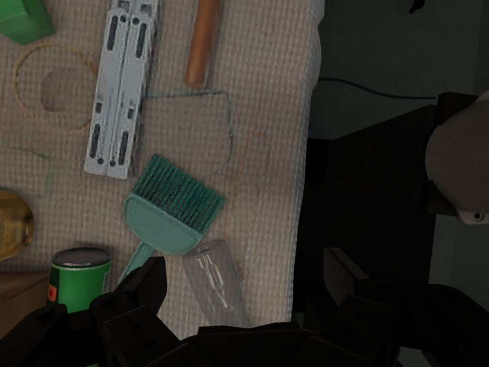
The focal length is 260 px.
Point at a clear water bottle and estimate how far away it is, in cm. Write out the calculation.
Position in the image: (221, 291)
Endpoints: (195, 297), (240, 281)
Apparent size = sqrt((240 - 195)^2 + (297 - 281)^2) = 48 px
Actual size: about 6.2 cm
Distance from the camera = focal length * actual size / apparent size = 260 * 6.2 / 48 = 33.6 cm
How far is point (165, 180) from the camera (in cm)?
37.6
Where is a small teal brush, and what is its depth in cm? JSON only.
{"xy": [141, 216], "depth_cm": 37.5}
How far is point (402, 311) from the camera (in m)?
0.09
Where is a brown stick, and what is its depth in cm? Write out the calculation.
Position in the image: (210, 18)
Endpoints: (191, 40), (213, 45)
Apparent size = sqrt((213 - 191)^2 + (45 - 40)^2) = 23 px
Actual size: about 2.9 cm
Distance from the camera = focal length * actual size / apparent size = 260 * 2.9 / 23 = 32.8 cm
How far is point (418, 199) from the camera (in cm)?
38.6
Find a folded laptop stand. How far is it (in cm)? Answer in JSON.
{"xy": [104, 147], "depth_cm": 36.5}
